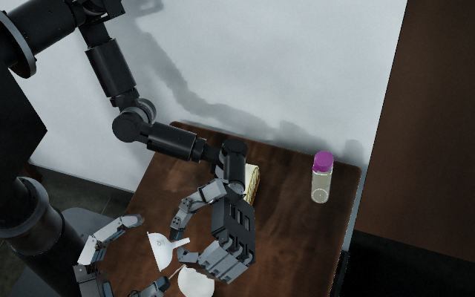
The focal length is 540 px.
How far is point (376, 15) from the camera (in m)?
1.148
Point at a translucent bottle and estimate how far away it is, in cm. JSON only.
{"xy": [318, 180], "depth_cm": 141.5}
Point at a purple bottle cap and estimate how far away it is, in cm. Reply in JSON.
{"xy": [321, 159], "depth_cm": 136.2}
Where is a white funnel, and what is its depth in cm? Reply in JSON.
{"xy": [158, 239], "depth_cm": 109.6}
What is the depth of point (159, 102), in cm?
172.1
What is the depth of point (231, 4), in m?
1.263
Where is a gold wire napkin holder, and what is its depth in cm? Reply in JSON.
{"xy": [255, 187], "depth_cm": 155.3}
